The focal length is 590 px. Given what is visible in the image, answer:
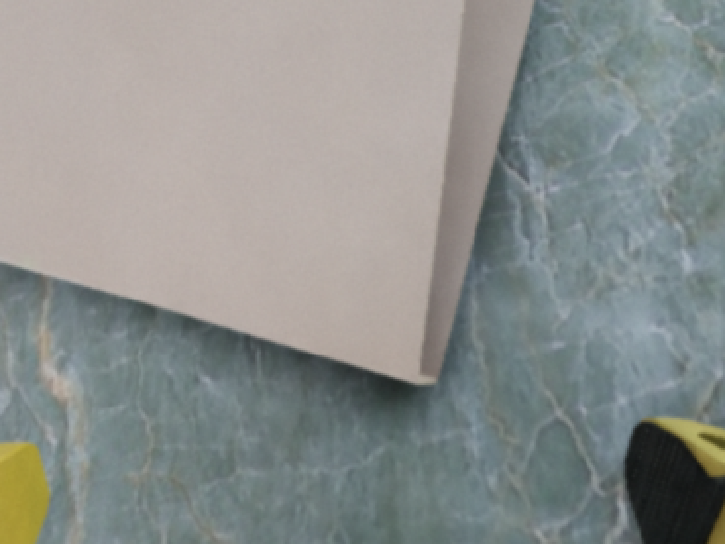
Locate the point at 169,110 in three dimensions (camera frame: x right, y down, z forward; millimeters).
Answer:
(-49, -41, 148)

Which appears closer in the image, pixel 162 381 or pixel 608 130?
pixel 608 130

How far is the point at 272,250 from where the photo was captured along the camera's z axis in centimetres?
14.6

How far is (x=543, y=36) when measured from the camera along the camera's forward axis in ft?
0.571

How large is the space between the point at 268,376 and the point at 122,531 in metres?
0.066

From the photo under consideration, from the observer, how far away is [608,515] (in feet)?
0.443

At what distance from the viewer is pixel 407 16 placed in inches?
4.60

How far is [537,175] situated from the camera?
0.163 m

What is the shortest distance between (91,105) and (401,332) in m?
0.106

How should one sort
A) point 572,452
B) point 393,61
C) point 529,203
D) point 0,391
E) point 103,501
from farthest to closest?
point 0,391 → point 103,501 → point 529,203 → point 572,452 → point 393,61

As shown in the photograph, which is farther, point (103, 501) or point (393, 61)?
point (103, 501)

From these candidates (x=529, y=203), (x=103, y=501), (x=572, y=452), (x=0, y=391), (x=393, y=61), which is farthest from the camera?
(x=0, y=391)

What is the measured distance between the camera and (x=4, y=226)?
190mm

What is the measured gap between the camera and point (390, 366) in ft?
0.456

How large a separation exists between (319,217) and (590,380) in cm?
7.6

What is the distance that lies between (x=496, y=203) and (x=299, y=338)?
2.61 inches

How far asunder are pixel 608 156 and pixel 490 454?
0.084 metres

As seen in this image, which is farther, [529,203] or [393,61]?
[529,203]

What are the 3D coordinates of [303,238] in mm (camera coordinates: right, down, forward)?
(-14, -8, 141)

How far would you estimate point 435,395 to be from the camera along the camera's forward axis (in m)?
0.157

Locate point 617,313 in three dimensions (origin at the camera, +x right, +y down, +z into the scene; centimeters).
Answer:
(6.2, 1.0, 14.6)

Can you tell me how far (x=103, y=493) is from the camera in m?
0.186

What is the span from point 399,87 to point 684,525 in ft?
0.296
